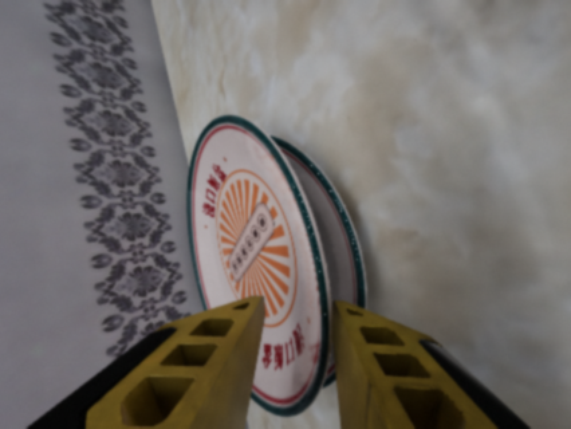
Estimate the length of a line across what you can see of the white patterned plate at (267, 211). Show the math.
Physical size ≈ 17.2 cm
Edge pixels: (222, 115), (297, 415)
Apparent size = √((297 − 222)² + (415 − 115)²) = 309 px
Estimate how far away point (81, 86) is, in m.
0.21
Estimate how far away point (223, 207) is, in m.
0.19
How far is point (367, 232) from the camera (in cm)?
12.3
